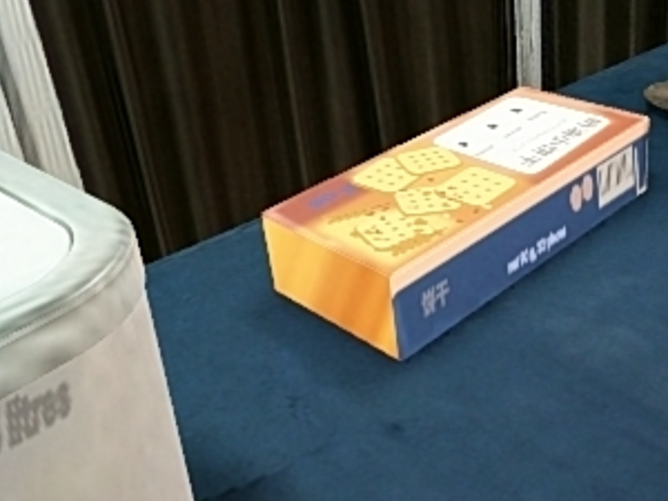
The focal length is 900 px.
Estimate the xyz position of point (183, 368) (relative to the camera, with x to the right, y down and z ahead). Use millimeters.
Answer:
(-69, 54, 423)

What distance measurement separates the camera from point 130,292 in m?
0.178

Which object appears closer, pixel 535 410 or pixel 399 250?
pixel 535 410

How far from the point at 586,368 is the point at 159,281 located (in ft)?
0.762

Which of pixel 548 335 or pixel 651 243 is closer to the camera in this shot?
pixel 548 335

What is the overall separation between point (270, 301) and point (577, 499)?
193 mm

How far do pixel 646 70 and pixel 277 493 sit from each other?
474 mm

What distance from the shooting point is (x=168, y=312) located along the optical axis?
465mm

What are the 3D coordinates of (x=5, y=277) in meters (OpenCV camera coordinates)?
(-0.061, 0.005, 0.174)

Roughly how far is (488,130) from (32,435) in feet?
1.213

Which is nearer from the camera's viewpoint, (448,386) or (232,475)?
(232,475)

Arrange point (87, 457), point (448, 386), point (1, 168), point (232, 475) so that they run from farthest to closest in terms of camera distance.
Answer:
point (448, 386), point (232, 475), point (1, 168), point (87, 457)

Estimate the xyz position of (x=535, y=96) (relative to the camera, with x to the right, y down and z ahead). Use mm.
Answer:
(121, -92, 528)

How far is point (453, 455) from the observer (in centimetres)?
35.2

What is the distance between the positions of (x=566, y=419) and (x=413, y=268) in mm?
89

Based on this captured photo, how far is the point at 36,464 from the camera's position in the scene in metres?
0.171

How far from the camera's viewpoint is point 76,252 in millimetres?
178

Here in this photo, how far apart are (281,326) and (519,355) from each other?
117 mm

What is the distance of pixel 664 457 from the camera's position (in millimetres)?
335

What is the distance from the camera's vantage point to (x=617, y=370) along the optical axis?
38.0 centimetres

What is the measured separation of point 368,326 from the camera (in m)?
0.412

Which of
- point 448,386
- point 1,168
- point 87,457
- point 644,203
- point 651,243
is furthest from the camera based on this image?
point 644,203

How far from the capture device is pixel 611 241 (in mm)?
468
